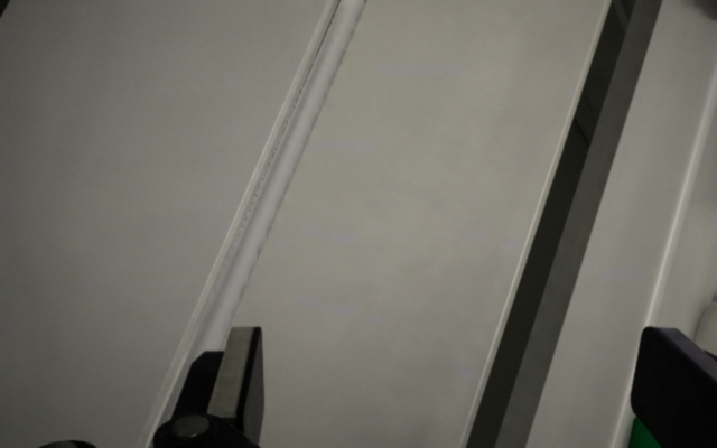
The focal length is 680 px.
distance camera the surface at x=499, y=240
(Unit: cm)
around 32.1 cm

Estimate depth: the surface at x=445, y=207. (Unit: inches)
around 13.6 in

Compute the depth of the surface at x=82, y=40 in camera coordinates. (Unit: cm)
around 64.1 cm

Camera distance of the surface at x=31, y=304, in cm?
around 51.0 cm

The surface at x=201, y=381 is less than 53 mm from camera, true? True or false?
false

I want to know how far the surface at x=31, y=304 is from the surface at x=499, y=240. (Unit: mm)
around 367 mm

